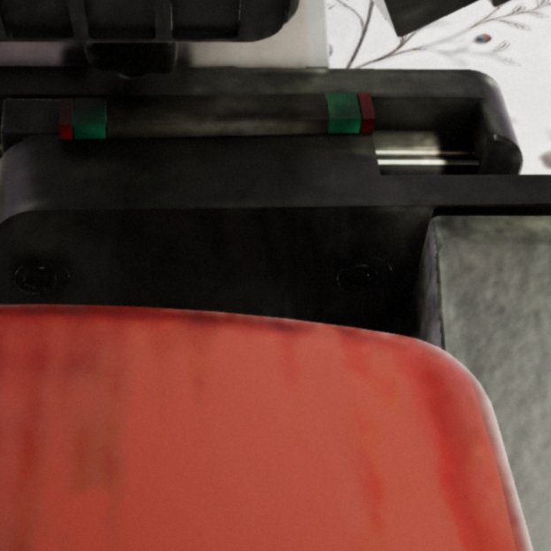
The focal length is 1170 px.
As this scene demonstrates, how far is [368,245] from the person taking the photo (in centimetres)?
14.0

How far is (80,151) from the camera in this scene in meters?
0.139

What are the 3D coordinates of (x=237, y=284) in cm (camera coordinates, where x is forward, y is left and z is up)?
(14.4, 0.5, -0.1)

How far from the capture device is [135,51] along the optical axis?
0.128 m

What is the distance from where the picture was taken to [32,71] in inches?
5.87

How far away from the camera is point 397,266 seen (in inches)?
5.64

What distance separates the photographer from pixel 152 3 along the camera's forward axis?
109mm

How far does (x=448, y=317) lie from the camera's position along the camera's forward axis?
12.8cm

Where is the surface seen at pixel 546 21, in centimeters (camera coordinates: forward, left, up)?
(47.0, -10.9, 10.3)

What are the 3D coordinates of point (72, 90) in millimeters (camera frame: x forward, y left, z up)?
(147, 26, 24)

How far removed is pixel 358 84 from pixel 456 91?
1.3 centimetres

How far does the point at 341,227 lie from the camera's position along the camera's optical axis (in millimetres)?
138

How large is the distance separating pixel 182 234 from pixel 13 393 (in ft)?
0.309

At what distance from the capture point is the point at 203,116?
0.140m
